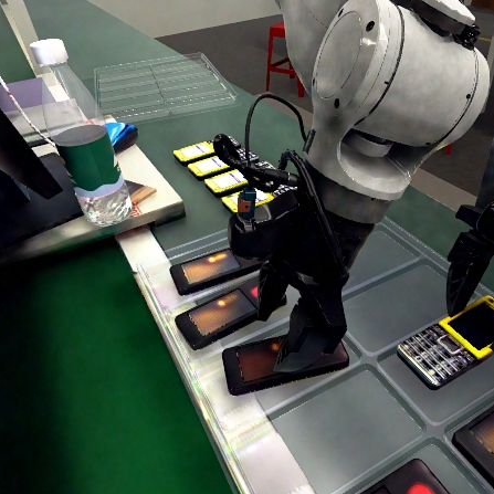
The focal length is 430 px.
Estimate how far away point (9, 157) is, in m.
0.47
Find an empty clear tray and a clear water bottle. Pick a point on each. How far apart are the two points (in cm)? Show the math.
Empty clear tray: pixel (188, 85), depth ≈ 116.7 cm
Clear water bottle: pixel (83, 133), depth ≈ 52.4 cm
Difference across the image ≈ 33.1 cm
Depth difference = 116.7 − 52.4 = 64.3 cm
Distance = √(difference across the image² + depth difference²) = √(33.1² + 64.3²) = 72.3 cm
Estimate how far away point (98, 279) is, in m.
0.59
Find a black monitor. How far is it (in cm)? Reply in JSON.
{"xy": [16, 207], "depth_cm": 65.8}
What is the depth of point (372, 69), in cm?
24.1
